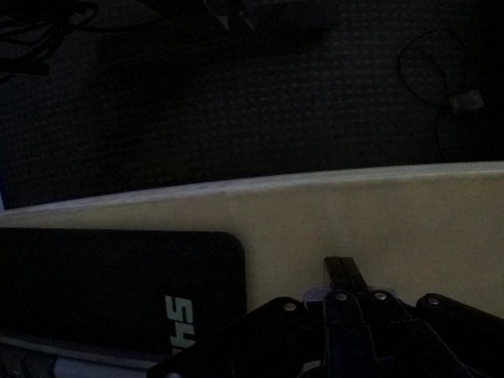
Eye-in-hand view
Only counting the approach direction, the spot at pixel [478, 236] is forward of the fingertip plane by 1.8 centimetres.
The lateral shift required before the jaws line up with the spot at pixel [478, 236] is 8.5 centimetres right.
